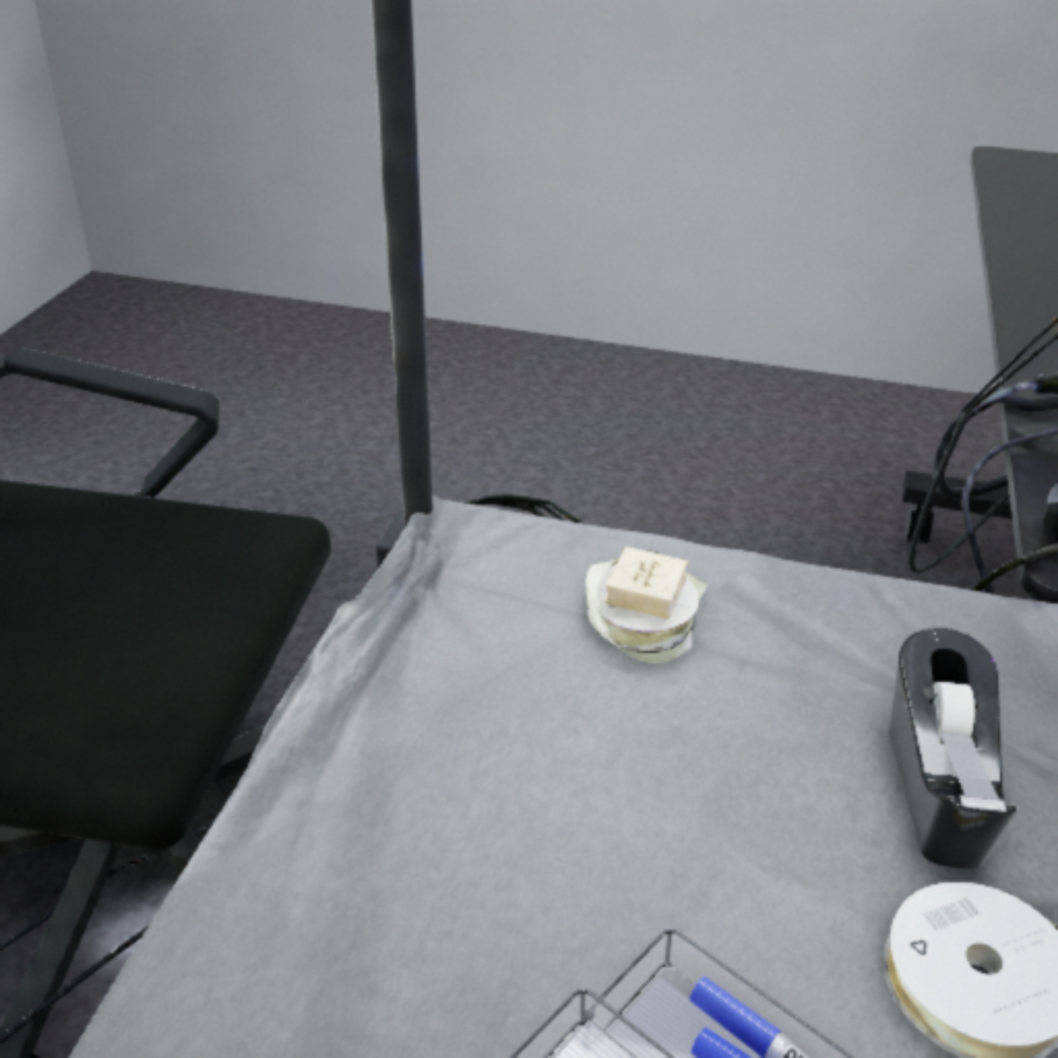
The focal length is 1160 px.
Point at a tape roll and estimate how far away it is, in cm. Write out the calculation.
Location: (955, 701)
Opposite edges: (953, 684), (953, 735)
Size in the image = 735 - 684 = 51 px
Actual size ≈ 3.2 cm
Distance from the camera = focal length * actual size / size in the image = 1160 * 3.2 / 51 = 72.8 cm
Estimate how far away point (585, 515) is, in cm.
225.7
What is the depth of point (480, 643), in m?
0.869
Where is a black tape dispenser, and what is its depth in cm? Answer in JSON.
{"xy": [947, 815], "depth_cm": 67.6}
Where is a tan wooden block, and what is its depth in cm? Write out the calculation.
Location: (649, 592)
Opposite edges: (611, 573), (681, 591)
Size in the image = sqrt((681 - 611)^2 + (591 - 573)^2) = 72 px
Actual size ≈ 5.6 cm
Distance from the camera = focal length * actual size / size in the image = 1160 * 5.6 / 72 = 90.2 cm
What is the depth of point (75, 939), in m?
1.363
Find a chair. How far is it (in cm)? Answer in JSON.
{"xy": [133, 604], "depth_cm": 130.5}
